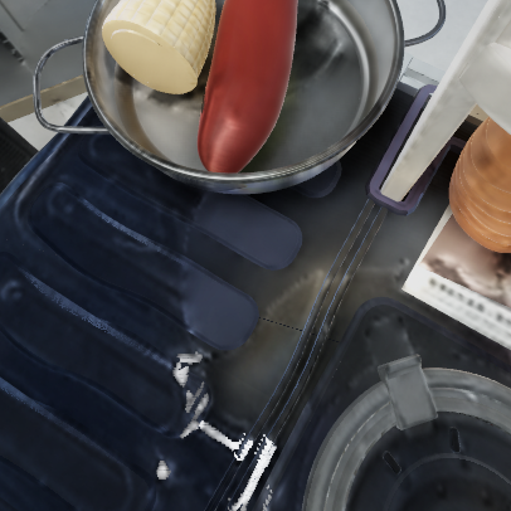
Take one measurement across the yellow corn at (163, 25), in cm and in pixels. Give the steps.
Actual span ≈ 3.1 cm
Edges: (114, 7), (209, 43)
Span in the image = √((209 - 114)² + (43 - 7)²) = 102 px
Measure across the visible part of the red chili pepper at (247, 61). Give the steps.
Actual span ≈ 2.6 cm
Edges: (212, 54), (290, 71)
Span in the image = √((290 - 212)² + (71 - 54)²) = 80 px
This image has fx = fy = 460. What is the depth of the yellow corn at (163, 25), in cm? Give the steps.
Distance from the camera = focal length · actual span / span in the image = 460 · 3.1 / 102 = 14.0 cm
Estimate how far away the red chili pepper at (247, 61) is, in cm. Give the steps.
Distance from the camera = focal length · actual span / span in the image = 460 · 2.6 / 80 = 14.9 cm
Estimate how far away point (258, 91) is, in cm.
13.9
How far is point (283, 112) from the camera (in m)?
0.162
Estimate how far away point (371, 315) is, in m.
0.138
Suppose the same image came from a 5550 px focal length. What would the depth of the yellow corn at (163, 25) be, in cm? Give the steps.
Distance from the camera = focal length · actual span / span in the image = 5550 · 3.1 / 102 = 168.7 cm
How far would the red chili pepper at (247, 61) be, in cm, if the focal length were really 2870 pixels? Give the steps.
Distance from the camera = focal length · actual span / span in the image = 2870 · 2.6 / 80 = 93.3 cm
